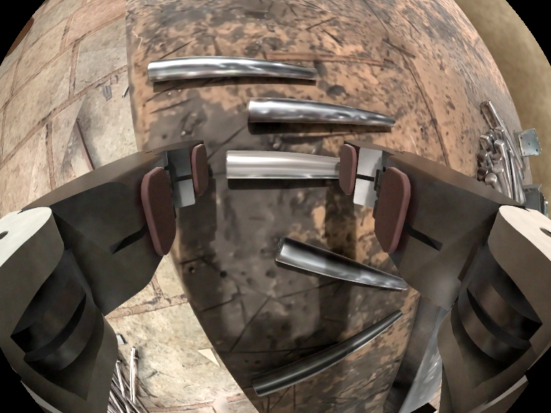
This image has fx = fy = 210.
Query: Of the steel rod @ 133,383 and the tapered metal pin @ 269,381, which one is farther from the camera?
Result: steel rod
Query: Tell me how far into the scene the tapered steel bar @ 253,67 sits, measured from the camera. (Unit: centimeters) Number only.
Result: 15.7
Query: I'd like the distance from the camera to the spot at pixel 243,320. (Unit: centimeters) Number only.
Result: 16.8
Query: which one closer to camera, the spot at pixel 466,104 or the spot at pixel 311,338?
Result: spot at pixel 311,338
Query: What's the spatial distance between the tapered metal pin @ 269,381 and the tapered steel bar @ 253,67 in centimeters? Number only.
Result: 28.2
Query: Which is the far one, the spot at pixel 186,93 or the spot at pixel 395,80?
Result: spot at pixel 395,80
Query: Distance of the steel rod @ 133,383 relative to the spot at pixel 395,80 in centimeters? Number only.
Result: 170.1
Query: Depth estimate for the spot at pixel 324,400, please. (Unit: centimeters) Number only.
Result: 18.2
